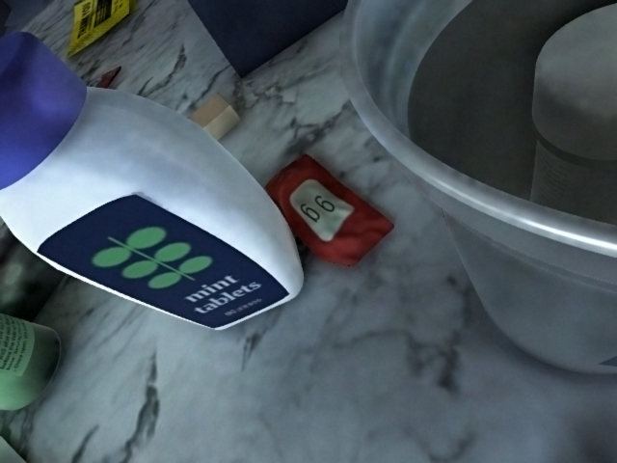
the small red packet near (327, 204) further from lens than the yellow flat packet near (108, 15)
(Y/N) N.
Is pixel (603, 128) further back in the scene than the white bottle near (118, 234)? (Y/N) N.
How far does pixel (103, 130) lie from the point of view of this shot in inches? 3.9 in.
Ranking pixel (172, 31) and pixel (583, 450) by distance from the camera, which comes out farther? Pixel (172, 31).
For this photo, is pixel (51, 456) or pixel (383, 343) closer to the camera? Pixel (383, 343).
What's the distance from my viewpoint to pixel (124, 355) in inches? 8.3 in.
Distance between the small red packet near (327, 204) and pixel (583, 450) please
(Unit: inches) 5.3 in.
